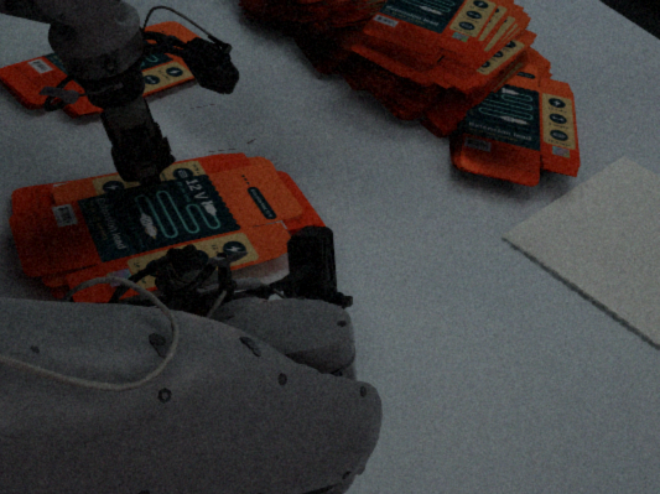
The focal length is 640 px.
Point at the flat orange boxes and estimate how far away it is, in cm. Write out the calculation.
Pixel: (504, 144)
Endpoints: (452, 132), (575, 120)
Size in pixels = √((575 − 452)² + (132 − 120)²) = 124 px
Actual size ≈ 17.8 cm
Distance = focal length × actual size ÷ size in pixels = 640 × 17.8 ÷ 124 = 91.9 cm
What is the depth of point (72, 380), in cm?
21.0
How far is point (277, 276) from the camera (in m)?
0.666
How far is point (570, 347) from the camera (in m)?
0.640
